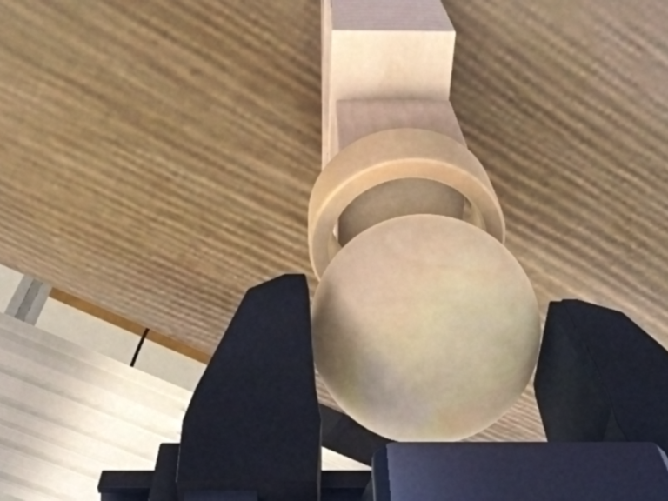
[request] What's the distance between the wooden ball at [403, 351] and the wooden ring at [346, 180], in centimetres?
[reply] 4.5 cm
[request] What's the distance between point [517, 88] and point [76, 69], in centimetres?
[reply] 14.2 cm
[request] What's the distance between point [279, 440] and point [199, 229], in centimetres?
[reply] 19.1 cm
[request] What's the distance between point [370, 380] and point [344, 377], in centimetres?
[reply] 0.6 cm
[request] Which sits in front relative to the camera, the wooden ring at [346, 180] or the wooden ball at [403, 351]?
[reply] the wooden ball
[request] Which is farther away in this picture, point [396, 126] or point [344, 377]?
[reply] point [396, 126]
[request] Please tell me the depth of point [370, 380] as seen from the camera. Answer in centimetres.
[reply] 13.4 cm
[request] Point [279, 440] — depth, in centimetres?
[reply] 10.6 cm
